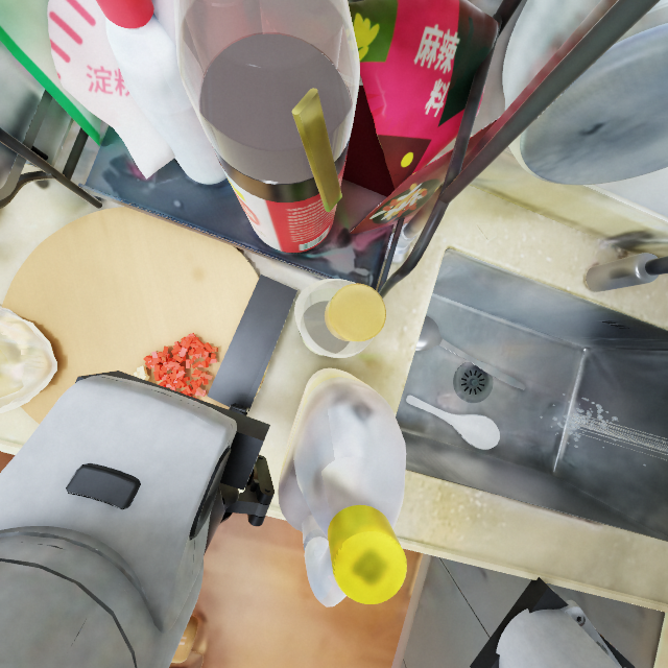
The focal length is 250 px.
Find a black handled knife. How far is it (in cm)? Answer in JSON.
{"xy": [270, 306], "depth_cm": 34.5}
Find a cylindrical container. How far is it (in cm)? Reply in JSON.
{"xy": [290, 137], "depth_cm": 14.0}
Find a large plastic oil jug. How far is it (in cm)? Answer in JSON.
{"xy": [327, 428], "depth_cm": 17.1}
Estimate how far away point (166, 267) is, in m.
0.333
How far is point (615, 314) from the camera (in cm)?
44.7
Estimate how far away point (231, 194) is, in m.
0.327
